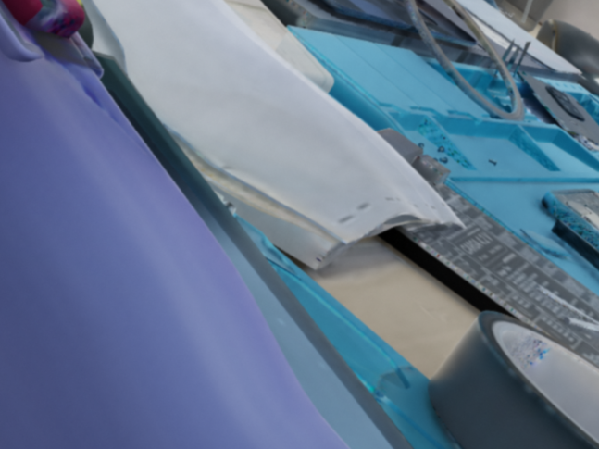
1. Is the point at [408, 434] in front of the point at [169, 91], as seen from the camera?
yep
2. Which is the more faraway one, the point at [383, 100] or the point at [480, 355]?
point at [383, 100]
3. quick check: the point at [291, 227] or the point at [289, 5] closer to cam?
point at [291, 227]
